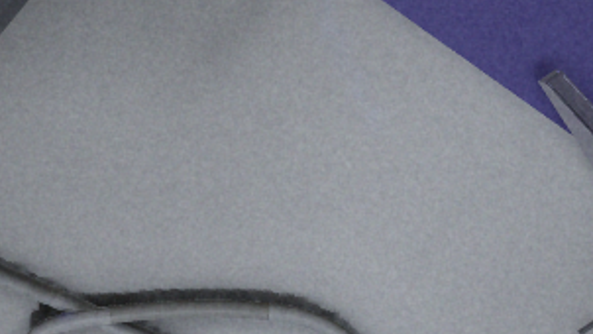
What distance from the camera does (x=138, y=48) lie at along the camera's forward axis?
427mm

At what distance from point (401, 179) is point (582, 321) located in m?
0.10

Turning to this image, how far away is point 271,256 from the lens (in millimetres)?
440

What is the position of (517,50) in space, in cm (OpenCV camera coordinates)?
(9.0, -4.8, 43.2)

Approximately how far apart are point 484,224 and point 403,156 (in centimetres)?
4.4

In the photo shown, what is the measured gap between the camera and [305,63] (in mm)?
431

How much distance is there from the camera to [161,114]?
1.414ft

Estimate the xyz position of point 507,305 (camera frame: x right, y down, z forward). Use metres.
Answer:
(0.088, 0.058, 0.447)

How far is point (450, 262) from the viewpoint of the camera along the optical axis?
0.44 meters

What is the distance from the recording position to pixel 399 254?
1.452 feet

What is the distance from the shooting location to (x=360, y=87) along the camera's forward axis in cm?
43.3

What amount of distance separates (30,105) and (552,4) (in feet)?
0.72

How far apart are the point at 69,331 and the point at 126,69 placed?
0.12 metres

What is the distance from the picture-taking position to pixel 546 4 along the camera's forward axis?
0.43 m

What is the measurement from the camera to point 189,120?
43.2 centimetres

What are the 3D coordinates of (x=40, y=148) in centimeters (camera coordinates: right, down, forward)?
(-10.9, -0.8, 43.0)
